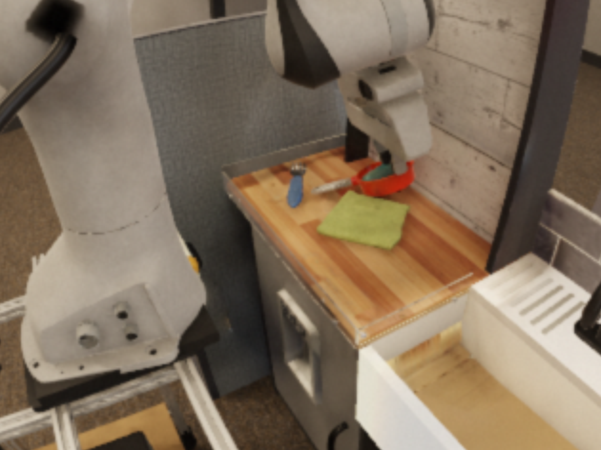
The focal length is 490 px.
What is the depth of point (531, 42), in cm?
47.9
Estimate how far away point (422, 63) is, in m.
0.64
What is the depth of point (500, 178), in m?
0.59
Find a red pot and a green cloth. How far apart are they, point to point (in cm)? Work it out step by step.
Red pot: at (382, 189), depth ~ 69.3 cm
Green cloth: at (357, 212), depth ~ 67.4 cm
Offset across the image ~ 4.9 cm
Depth offset = 69.3 - 67.4 = 1.9 cm
Straight-line distance = sqrt(offset across the image**2 + depth offset**2) = sqrt(4.9**2 + 1.9**2) = 5.3 cm
